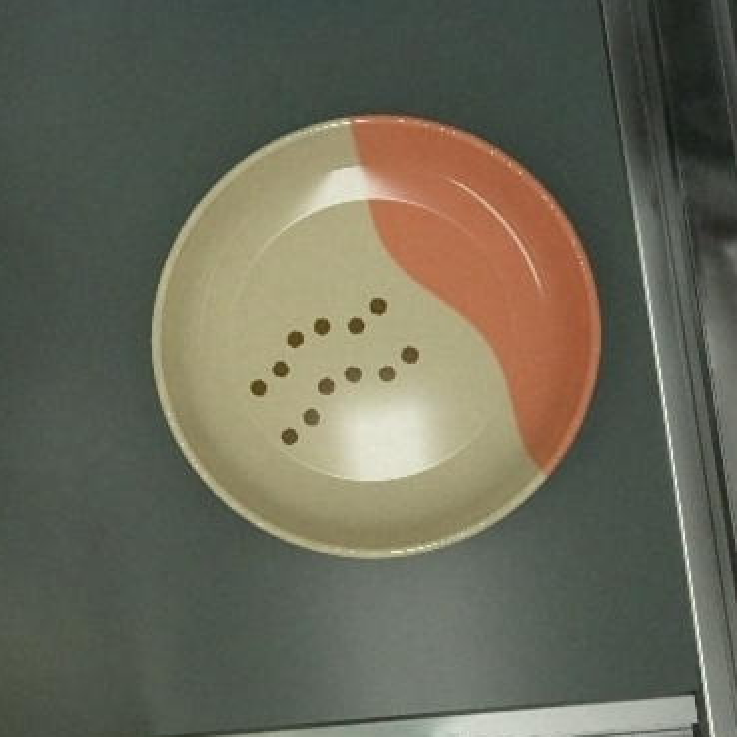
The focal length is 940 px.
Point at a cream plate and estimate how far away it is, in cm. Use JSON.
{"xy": [400, 382], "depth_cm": 35.3}
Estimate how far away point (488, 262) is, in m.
0.35
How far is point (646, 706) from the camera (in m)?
0.36
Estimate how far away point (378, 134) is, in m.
0.34
